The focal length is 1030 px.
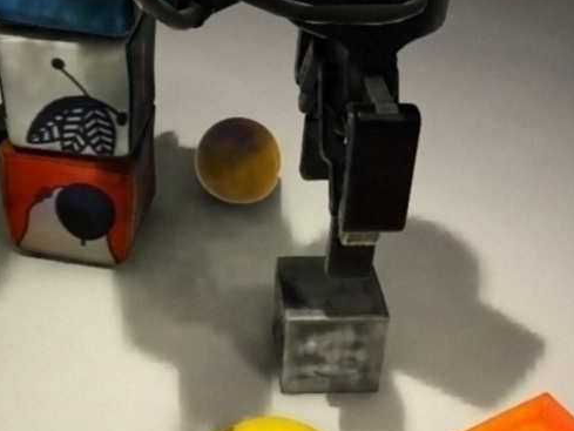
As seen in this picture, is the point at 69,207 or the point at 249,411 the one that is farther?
the point at 69,207

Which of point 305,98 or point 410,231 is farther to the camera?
point 410,231

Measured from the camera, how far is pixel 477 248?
692mm

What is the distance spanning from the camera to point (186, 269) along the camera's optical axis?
25.58 inches

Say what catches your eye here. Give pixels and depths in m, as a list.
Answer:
- white cube (109,100): 0.574 m
- orange fruit (249,161): 0.681 m
- orange plush cube (73,203): 0.613 m
- grey block (319,323): 0.541 m

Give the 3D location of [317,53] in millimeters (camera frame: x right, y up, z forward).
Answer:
(14, 75, 476)

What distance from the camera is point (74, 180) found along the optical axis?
1.985 ft

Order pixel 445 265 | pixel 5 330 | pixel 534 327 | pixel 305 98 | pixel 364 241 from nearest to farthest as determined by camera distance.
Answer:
pixel 364 241 → pixel 305 98 → pixel 5 330 → pixel 534 327 → pixel 445 265

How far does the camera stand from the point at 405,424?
1.826 feet

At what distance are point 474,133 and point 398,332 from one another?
25.5cm

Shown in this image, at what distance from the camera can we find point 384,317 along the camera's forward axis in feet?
1.777

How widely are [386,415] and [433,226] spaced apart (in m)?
0.185

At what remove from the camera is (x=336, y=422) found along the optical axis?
55.4 centimetres

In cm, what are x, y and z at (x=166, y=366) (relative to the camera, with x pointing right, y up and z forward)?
(-6.8, -8.5, 57.8)

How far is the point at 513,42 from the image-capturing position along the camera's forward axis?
958mm

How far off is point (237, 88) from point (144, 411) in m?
0.366

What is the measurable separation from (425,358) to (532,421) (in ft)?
0.590

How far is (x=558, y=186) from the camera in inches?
30.03
